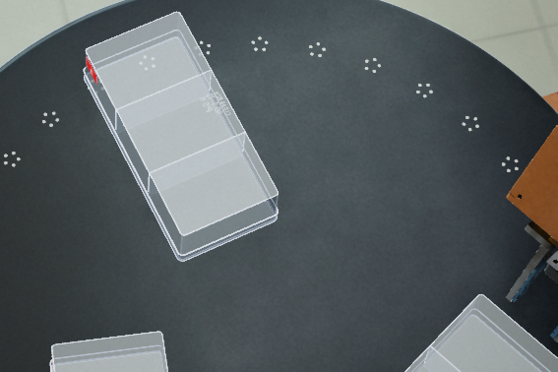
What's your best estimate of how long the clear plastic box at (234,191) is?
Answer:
0.21 m.
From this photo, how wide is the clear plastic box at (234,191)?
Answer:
0.10 m.
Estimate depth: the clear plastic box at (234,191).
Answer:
2.05 m.
